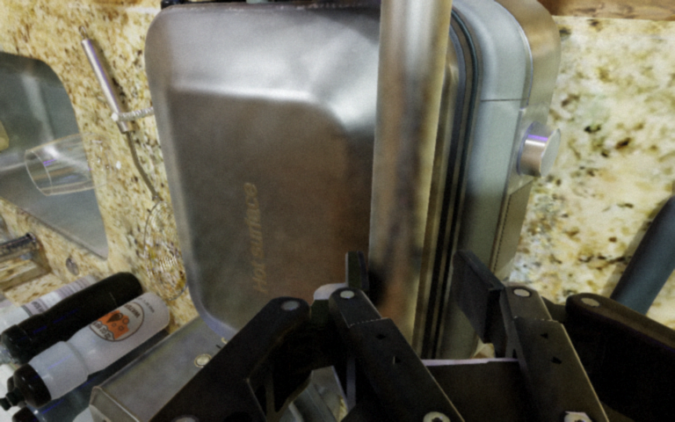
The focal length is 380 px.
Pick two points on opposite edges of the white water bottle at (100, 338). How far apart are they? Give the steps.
Real size ≈ 7.3 cm
Edges: (90, 323), (114, 361)
Size in the image = √((114 - 90)² + (361 - 323)²) = 45 px
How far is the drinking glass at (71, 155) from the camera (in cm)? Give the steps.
Real size ≈ 8.0 cm
Edges: (68, 135), (79, 191)
Size in the image = √((79 - 68)² + (191 - 135)²) = 57 px
Distance = focal length × real size / size in the image = 380 × 8.0 / 57 = 53.3 cm
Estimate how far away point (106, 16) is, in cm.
49.3
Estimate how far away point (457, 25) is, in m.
0.193
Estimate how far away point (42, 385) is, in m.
0.541
